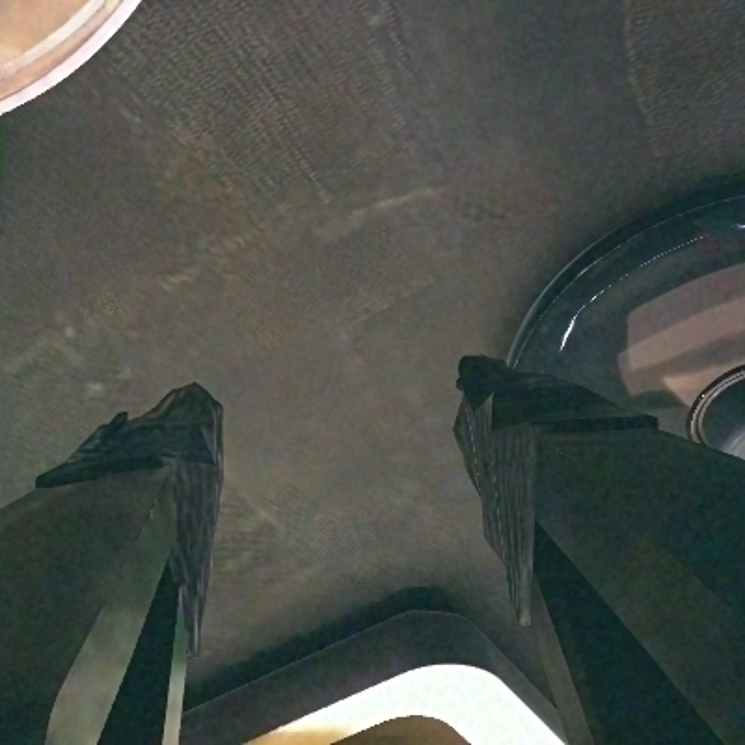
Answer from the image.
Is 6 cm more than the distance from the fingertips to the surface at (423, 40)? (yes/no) No.
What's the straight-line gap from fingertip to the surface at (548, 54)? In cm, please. 13.2 cm.
